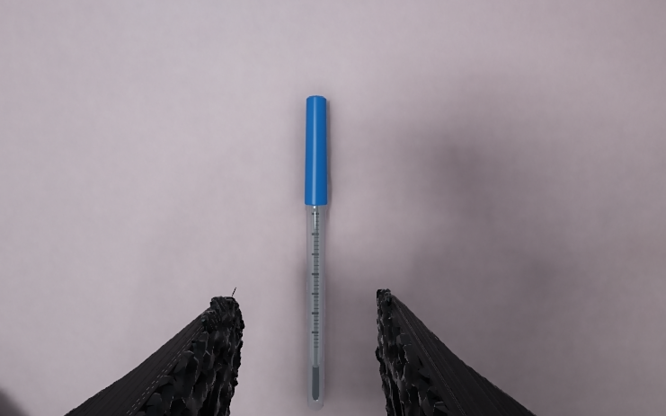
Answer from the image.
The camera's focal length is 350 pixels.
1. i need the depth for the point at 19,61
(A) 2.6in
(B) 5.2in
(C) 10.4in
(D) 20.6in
B
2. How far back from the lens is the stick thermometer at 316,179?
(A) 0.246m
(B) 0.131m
B
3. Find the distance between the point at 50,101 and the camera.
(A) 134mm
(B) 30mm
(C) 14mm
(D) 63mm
A
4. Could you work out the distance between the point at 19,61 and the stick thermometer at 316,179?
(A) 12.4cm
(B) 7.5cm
A
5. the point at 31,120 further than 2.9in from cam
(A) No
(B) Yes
B
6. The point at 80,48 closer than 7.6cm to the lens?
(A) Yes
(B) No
B
